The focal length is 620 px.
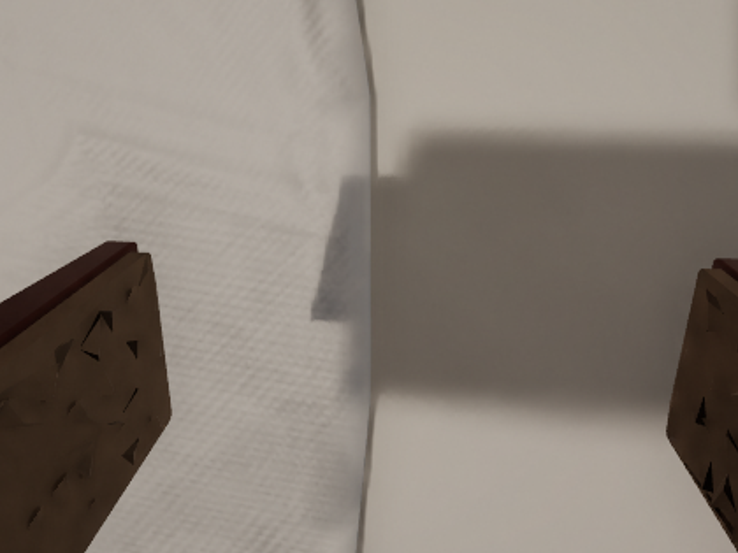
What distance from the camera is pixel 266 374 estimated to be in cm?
11.2

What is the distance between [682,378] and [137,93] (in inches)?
3.93

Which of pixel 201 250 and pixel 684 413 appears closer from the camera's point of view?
pixel 684 413

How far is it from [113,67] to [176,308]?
0.045 meters

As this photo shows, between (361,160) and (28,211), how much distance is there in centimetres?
6.0

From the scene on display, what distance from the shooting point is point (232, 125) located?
0.371 ft

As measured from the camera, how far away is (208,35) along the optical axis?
0.373 feet

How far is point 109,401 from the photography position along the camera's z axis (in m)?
0.063

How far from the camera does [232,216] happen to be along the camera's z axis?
0.113m

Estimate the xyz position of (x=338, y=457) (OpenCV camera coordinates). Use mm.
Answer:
(-5, 32, 111)

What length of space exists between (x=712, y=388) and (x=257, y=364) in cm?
7.4

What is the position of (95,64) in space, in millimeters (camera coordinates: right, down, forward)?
(-49, -38, 115)

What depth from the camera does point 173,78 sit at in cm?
11.4

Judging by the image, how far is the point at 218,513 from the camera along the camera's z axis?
112 millimetres

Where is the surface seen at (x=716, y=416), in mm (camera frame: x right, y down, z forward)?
(36, 14, 62)

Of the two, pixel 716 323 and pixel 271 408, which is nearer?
pixel 716 323

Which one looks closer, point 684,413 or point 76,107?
point 684,413

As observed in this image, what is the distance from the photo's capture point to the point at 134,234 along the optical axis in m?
0.114

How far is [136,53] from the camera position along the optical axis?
0.375ft
